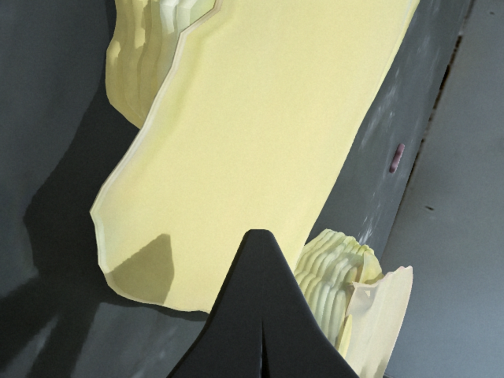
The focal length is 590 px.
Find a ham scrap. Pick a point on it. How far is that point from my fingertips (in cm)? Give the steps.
Where the fingertips would meet: pixel (258, 252), depth ≈ 11.0 cm
Ham scrap: pixel (397, 157), depth ≈ 40.5 cm
Forward = object depth - fingertip depth = 40.5 - 11.0 = 29.5 cm
Right of the fingertips ≈ 9.9 cm
Down from the fingertips ≈ -3.4 cm
Total distance = sqrt(forward^2 + right^2 + down^2) = sqrt(29.5^2 + 9.9^2 + (-3.4)^2) = 31.3 cm
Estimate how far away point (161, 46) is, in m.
0.112
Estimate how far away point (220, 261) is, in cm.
15.2
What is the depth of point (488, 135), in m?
0.571
